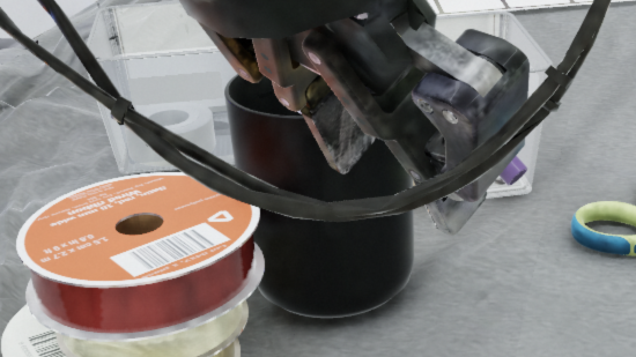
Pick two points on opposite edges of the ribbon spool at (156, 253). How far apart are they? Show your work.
Real span ≈ 9.0 cm
Edges: (31, 277), (253, 236)
Apparent span = √((253 − 31)² + (277 − 236)²) = 226 px
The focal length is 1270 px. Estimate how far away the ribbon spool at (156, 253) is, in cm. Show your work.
Depth = focal length × real span / apparent span = 1270 × 9.0 / 226 = 50.6 cm
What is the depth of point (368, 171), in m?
0.545
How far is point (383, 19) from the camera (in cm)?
35.3
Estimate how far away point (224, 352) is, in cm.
53.8
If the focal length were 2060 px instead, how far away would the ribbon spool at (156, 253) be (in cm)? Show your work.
Depth = focal length × real span / apparent span = 2060 × 9.0 / 226 = 82.0 cm
